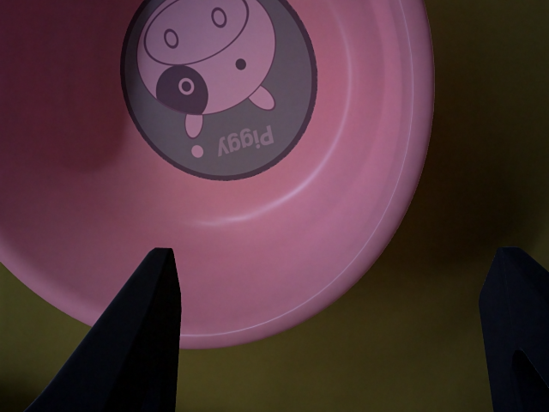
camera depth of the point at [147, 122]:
48.2 cm
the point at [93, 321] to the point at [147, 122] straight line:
16.5 cm
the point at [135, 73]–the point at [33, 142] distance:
9.3 cm
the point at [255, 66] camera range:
44.6 cm
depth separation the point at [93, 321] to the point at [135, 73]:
7.1 cm
